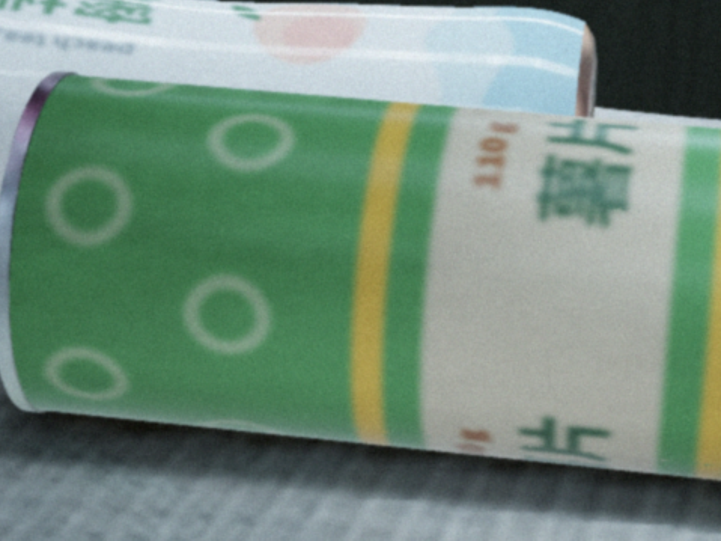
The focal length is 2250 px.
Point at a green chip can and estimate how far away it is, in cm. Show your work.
Position in the image: (161, 273)
Edge pixels: (423, 448), (452, 105)
Size in pixels = √((452 − 423)² + (448 − 105)²) = 344 px
Physical size ≈ 6.4 cm
Distance = focal length × physical size / size in pixels = 2250 × 6.4 / 344 = 41.9 cm
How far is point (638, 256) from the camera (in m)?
0.40
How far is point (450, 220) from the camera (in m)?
0.40
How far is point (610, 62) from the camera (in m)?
1.39
